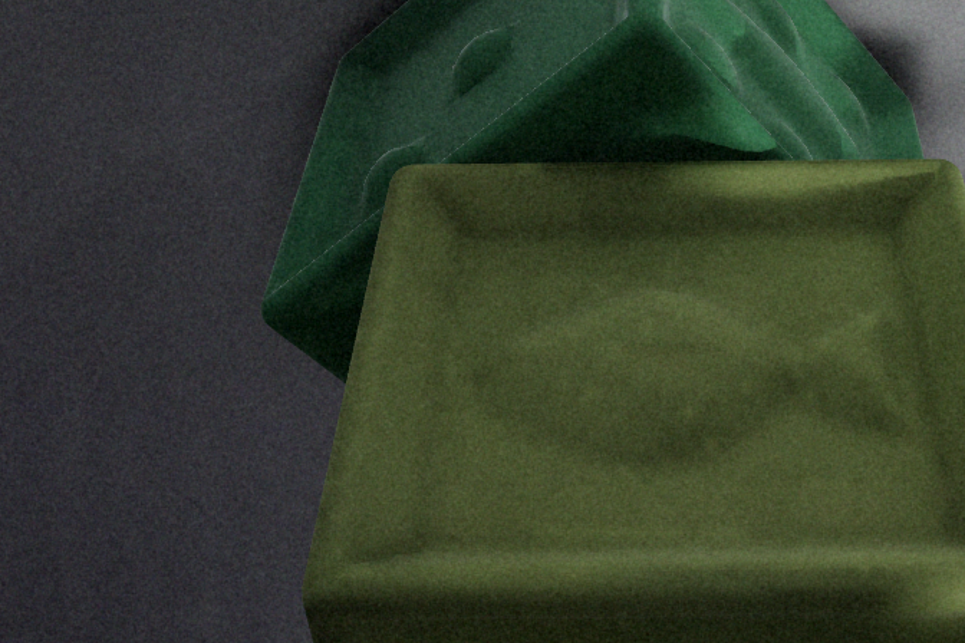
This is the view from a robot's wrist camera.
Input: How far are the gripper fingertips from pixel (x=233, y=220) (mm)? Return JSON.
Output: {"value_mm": 114}
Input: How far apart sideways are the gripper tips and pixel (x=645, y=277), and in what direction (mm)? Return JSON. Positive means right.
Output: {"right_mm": -6}
